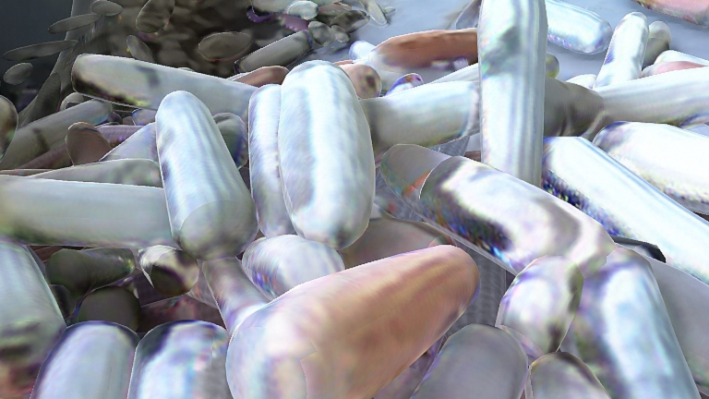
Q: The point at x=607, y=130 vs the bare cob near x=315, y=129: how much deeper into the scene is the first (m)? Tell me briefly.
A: It's 0.078 metres deeper.
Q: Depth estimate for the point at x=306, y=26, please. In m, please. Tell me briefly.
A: Close to 0.869 metres.
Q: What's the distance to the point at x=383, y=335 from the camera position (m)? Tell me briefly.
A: Around 0.165 metres.
